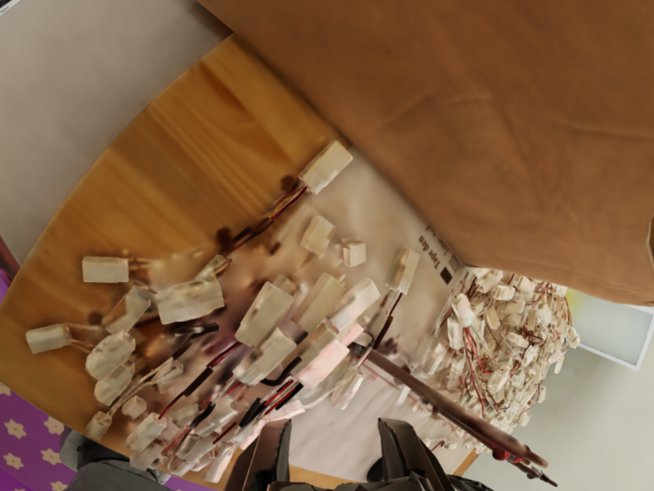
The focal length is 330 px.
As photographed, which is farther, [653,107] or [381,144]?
[381,144]

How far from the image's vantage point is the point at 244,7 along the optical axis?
0.412 ft

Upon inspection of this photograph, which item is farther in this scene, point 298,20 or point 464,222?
point 464,222

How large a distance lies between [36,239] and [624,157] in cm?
27.0

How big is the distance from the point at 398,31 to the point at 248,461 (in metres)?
0.174

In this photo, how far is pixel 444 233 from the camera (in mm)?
239

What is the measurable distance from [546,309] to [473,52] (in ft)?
1.058

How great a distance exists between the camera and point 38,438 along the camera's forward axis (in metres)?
0.388

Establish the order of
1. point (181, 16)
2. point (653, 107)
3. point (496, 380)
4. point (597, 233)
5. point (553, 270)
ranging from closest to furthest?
1. point (653, 107)
2. point (597, 233)
3. point (181, 16)
4. point (553, 270)
5. point (496, 380)

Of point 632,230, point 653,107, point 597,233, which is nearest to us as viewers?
point 653,107

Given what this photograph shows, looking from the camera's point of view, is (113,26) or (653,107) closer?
(653,107)

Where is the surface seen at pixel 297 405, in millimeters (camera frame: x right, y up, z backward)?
(-20, -111, -209)

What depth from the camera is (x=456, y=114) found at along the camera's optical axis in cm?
14.5

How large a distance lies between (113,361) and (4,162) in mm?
128

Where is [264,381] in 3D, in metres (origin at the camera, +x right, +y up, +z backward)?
(-0.031, -0.067, -0.152)

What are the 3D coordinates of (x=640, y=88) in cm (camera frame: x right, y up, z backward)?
(8.5, 4.2, -5.3)

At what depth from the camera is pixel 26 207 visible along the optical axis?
5.03 inches

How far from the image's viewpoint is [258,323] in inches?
5.49

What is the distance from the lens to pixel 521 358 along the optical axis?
0.306 metres

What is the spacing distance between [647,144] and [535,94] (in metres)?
0.043

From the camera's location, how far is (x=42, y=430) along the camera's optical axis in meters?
0.393

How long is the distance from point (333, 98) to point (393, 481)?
169 millimetres

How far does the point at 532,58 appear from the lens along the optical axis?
7.8 centimetres
